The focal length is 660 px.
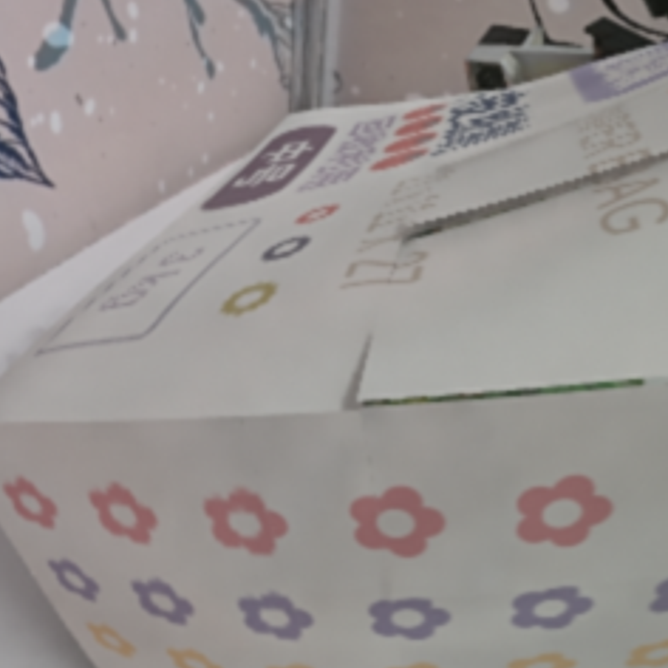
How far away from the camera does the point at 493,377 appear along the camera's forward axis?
0.079m

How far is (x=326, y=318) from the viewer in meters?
0.100

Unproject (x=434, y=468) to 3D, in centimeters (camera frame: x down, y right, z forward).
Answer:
(1.7, 1.4, 8.6)

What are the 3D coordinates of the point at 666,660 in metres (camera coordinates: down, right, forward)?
(0.061, 0.068, 0.109)

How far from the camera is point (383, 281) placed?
102 millimetres

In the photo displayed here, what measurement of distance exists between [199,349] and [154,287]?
36 millimetres

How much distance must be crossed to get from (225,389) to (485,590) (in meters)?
0.050

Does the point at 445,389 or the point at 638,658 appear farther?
the point at 638,658

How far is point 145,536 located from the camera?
107 millimetres

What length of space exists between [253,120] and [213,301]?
60.7cm

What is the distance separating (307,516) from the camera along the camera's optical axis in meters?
0.095

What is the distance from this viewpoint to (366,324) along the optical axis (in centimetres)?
9.5

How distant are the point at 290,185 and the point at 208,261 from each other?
0.193 feet

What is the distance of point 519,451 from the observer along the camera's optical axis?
0.082 meters

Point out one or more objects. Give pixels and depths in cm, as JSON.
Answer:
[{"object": "white paper bag", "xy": [182, 437], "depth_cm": 9.3}]

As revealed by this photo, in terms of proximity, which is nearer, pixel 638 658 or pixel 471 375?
pixel 471 375

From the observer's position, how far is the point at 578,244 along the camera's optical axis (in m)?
0.090
